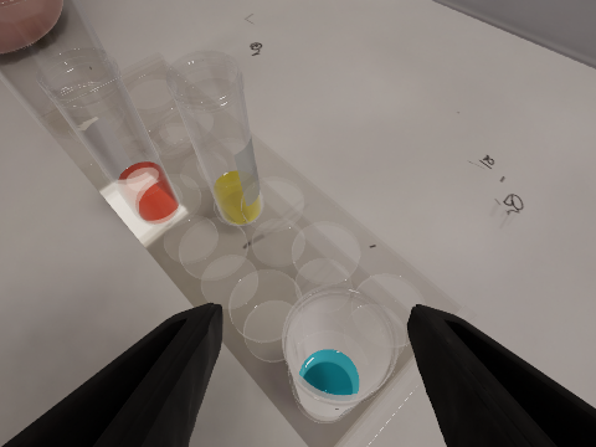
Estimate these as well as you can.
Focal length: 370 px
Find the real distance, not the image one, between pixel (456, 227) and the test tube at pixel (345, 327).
roughly 15.5 centimetres
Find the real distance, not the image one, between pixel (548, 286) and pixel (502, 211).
roughly 5.8 centimetres
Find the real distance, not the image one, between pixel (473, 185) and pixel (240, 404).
roughly 21.5 centimetres
